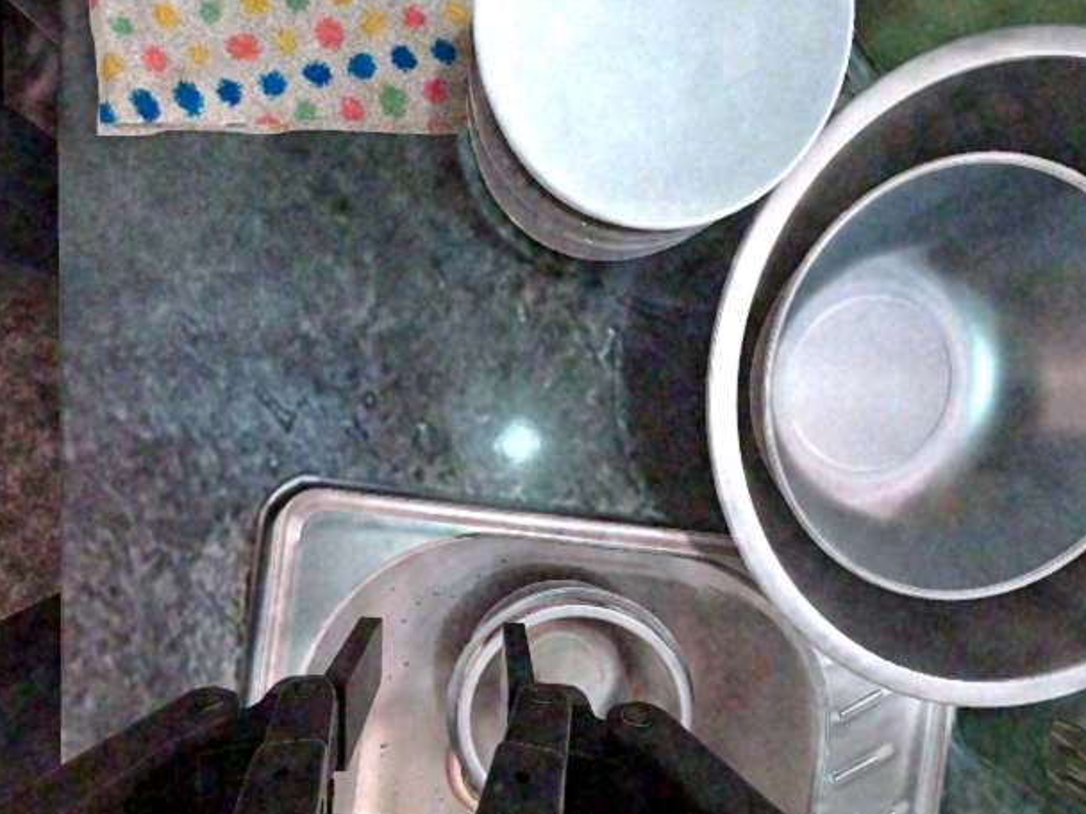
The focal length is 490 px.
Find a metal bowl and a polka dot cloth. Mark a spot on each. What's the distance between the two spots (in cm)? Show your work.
Metal bowl: at (970, 425), depth ≈ 28.5 cm
Polka dot cloth: at (388, 61), depth ≈ 26.0 cm
Offset across the image ≈ 38.5 cm
Depth offset = 28.5 - 26.0 = 2.5 cm
Distance = sqrt(offset across the image^2 + depth offset^2) = sqrt(38.5^2 + 2.5^2) = 38.6 cm
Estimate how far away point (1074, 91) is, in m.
0.21
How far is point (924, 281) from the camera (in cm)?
27.6
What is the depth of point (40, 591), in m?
1.00
